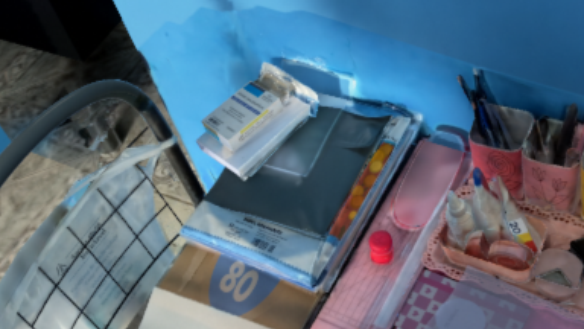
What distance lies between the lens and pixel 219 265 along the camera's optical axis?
115.6 centimetres

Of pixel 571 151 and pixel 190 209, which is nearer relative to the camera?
pixel 571 151

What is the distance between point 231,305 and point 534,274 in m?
0.40

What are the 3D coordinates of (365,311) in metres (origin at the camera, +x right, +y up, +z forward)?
(0.097, -0.193, 1.075)

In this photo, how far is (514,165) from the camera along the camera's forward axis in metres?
1.08

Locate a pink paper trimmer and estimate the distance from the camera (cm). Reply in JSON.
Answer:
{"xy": [352, 305], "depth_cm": 108.5}

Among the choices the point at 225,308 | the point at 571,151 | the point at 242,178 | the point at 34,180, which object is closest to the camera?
the point at 571,151

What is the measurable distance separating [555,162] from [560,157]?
0.01 m

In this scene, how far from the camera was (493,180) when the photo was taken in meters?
1.12

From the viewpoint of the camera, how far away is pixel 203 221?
3.797 feet

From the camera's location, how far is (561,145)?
108.2 centimetres

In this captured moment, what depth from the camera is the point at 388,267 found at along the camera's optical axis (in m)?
1.11

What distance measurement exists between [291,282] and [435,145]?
0.32 m

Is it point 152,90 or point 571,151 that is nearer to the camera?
point 571,151

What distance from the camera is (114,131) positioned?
254.8 cm

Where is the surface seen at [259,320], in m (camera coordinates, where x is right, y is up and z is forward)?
(-0.044, -0.208, 1.086)

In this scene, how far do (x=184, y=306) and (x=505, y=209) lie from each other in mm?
450

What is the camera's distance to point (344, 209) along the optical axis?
1132 millimetres
